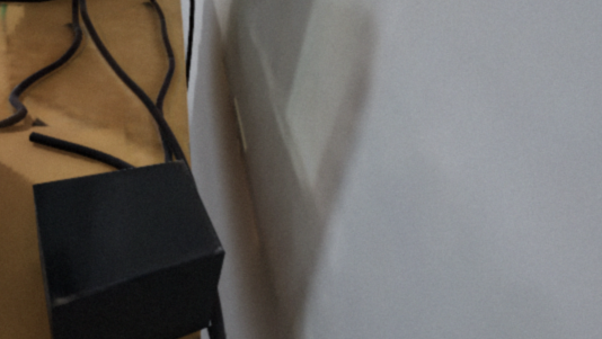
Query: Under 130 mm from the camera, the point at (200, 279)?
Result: no
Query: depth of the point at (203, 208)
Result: Approximately 237 mm.
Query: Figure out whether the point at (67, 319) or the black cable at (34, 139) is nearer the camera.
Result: The point at (67, 319).
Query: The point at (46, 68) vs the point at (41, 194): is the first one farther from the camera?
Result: yes
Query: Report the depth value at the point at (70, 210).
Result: The depth is 221 mm.
